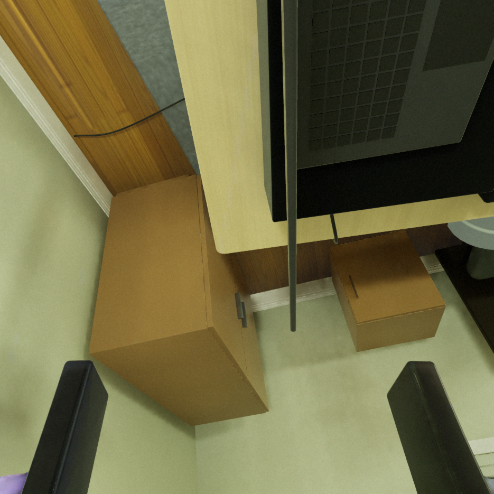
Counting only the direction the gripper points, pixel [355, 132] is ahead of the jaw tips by 36.4 cm.
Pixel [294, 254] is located 15.5 cm from the end effector's fingertips.
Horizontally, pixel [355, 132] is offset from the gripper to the right.
